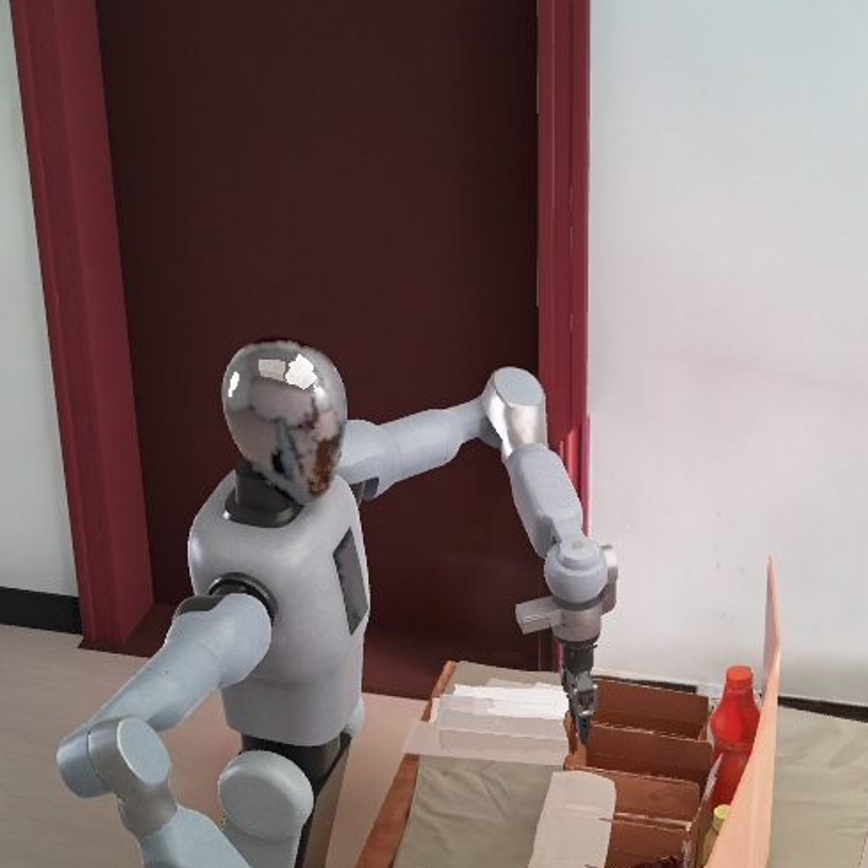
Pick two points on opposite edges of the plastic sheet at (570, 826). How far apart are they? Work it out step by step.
True span ≈ 11.1 cm
Opposite edges: (538, 820), (609, 834)
Span in the image = sqrt((609 - 538)^2 + (834 - 820)^2) = 72 px
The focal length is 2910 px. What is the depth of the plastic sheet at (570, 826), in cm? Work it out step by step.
Depth = focal length * true span / span in the image = 2910 * 11.1 / 72 = 448.6 cm
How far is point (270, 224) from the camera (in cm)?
552.6
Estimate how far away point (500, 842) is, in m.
4.752
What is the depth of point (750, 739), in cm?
468.3
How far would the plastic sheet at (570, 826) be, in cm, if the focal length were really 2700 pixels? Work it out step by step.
Depth = focal length * true span / span in the image = 2700 * 11.1 / 72 = 416.2 cm
